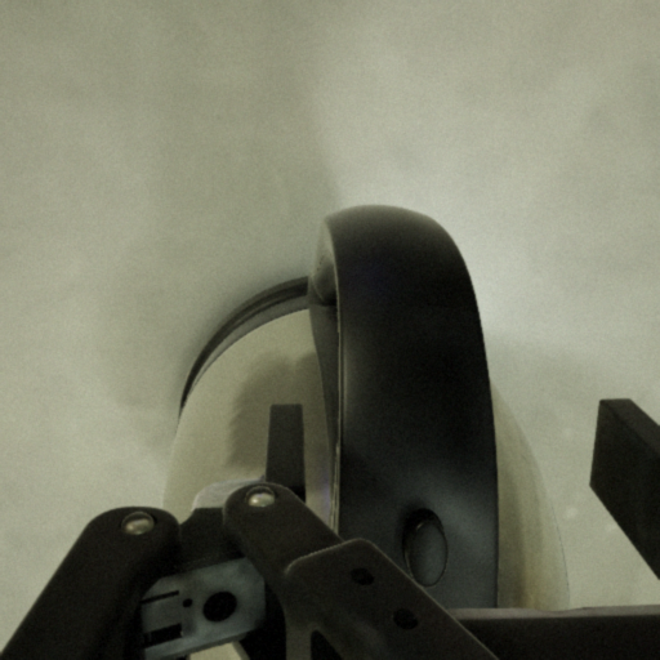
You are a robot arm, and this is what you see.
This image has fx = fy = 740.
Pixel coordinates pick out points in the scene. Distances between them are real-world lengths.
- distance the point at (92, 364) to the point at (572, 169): 26 centimeters
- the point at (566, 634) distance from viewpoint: 9 centimeters
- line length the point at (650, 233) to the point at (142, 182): 25 centimeters
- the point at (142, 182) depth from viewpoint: 35 centimeters
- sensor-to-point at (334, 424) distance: 23 centimeters
